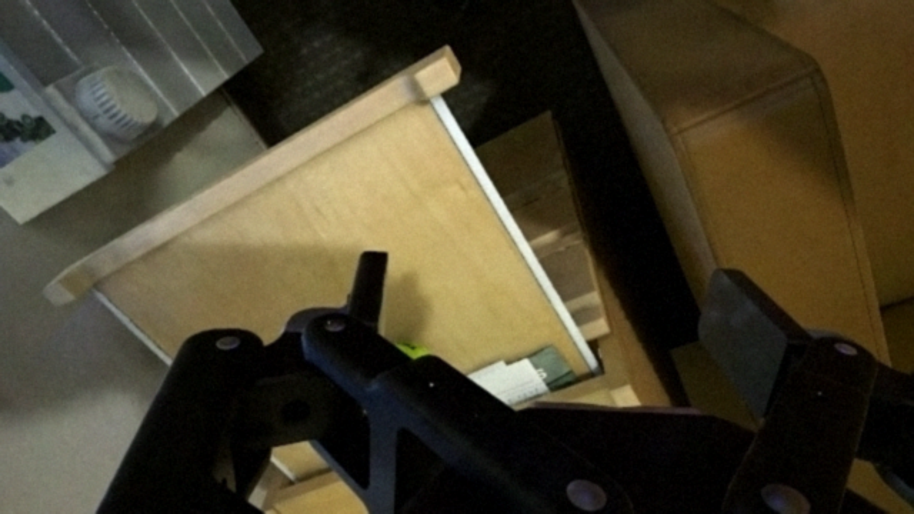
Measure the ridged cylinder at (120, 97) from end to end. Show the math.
Physical span ~ 6.5 cm
Endpoints: (90, 123), (142, 80)
Apparent span = sqrt((142 - 90)**2 + (123 - 80)**2) = 67 px
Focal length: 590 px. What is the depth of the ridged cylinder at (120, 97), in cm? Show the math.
Depth = focal length * physical span / apparent span = 590 * 6.5 / 67 = 57.2 cm
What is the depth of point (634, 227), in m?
1.235
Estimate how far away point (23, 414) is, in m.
0.519
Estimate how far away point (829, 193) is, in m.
0.421
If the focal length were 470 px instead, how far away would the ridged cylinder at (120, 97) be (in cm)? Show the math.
Depth = focal length * physical span / apparent span = 470 * 6.5 / 67 = 45.6 cm
